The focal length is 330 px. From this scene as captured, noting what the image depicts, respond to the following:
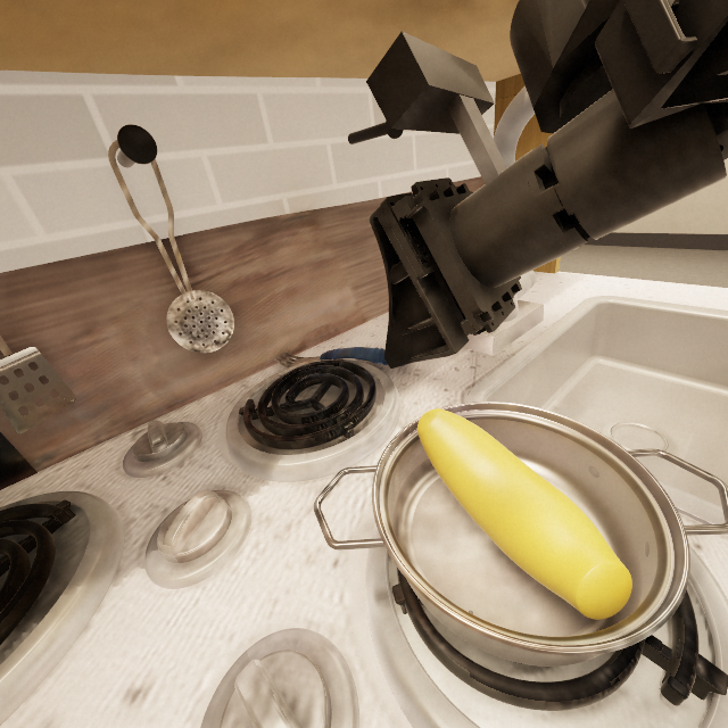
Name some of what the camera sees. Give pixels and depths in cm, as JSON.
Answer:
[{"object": "hanging slotted turner", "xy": [31, 378], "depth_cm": 19.6}, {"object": "stove knob", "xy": [149, 449], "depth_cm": 23.0}, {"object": "hanging strainer ladle", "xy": [192, 303], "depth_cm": 25.0}, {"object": "yellow banana", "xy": [546, 535], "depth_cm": 10.4}]

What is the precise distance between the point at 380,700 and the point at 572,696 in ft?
0.198

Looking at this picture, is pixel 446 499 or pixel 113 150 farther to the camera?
pixel 113 150

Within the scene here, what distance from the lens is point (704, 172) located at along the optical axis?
128 millimetres

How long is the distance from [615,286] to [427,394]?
0.302 meters

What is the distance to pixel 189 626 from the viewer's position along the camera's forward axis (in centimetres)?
14.1

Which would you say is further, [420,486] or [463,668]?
[420,486]

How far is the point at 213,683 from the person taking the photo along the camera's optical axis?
0.404 ft

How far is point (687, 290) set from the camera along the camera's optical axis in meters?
0.351

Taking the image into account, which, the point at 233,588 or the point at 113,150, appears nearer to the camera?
the point at 233,588

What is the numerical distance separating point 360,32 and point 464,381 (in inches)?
9.57

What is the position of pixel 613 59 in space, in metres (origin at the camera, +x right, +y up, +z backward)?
(0.083, 0.101, -0.110)

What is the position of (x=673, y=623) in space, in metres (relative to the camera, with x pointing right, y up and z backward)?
(0.101, -0.085, -0.108)

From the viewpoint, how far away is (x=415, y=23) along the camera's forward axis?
0.675ft

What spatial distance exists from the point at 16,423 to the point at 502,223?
11.60 inches

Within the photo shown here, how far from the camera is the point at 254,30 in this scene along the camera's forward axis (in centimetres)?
17.9

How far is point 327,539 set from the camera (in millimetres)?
118

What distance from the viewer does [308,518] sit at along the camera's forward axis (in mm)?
178
